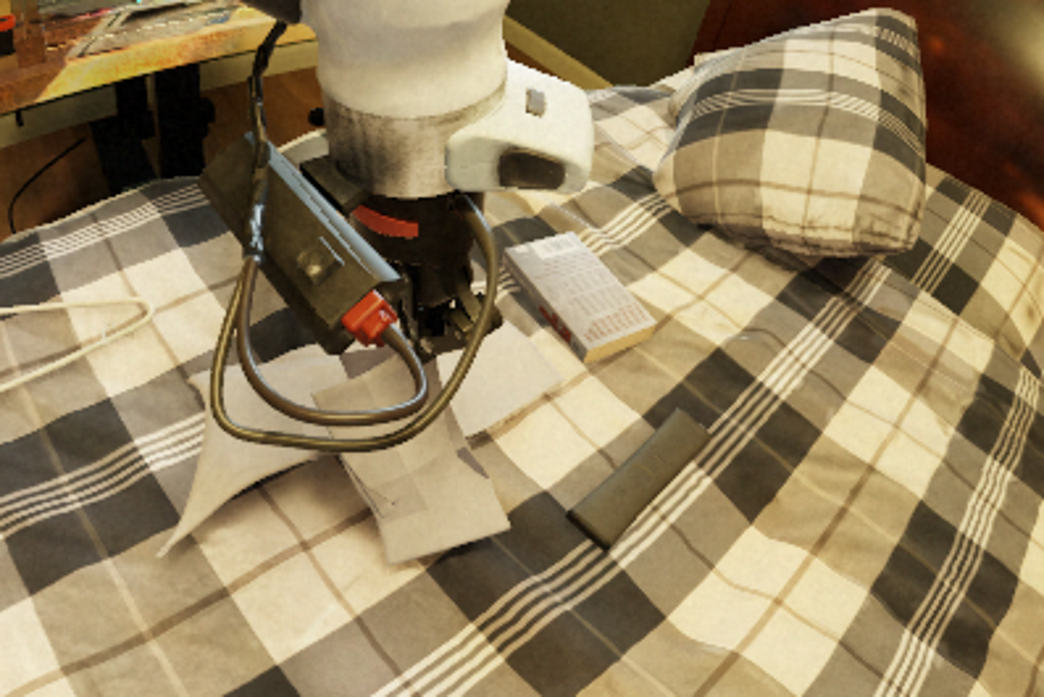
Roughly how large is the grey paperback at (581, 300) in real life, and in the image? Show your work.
True span ≈ 17.7 cm
Endpoints: (529, 242), (625, 349)
Span in the image = √((625 - 529)² + (349 - 242)²) = 144 px
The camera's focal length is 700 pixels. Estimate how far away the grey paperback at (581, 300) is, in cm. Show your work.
Depth = focal length · true span / span in the image = 700 · 17.7 / 144 = 86.0 cm
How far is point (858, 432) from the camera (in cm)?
74.1
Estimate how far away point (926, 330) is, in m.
0.889
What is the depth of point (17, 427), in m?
0.541
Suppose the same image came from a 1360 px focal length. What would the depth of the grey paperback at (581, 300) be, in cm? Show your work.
Depth = focal length · true span / span in the image = 1360 · 17.7 / 144 = 167.2 cm
